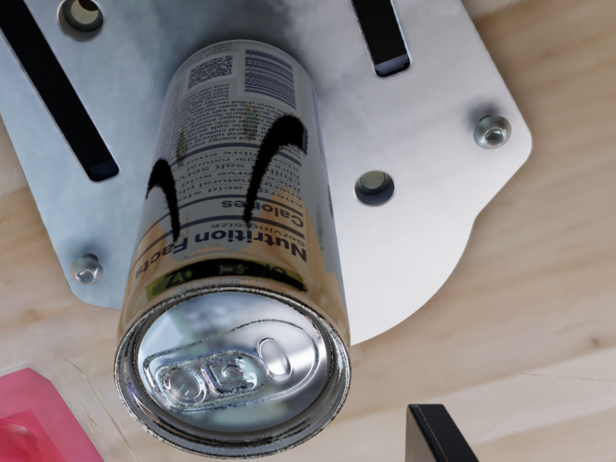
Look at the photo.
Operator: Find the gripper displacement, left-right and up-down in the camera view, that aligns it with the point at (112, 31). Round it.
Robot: 0.03 m to the left / 0.09 m up.
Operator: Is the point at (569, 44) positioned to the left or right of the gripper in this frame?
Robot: Right.
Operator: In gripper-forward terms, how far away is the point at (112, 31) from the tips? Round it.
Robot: ~0.12 m.
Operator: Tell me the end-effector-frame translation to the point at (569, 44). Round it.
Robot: 0.13 m to the right / 0.08 m up / 0.15 m forward.
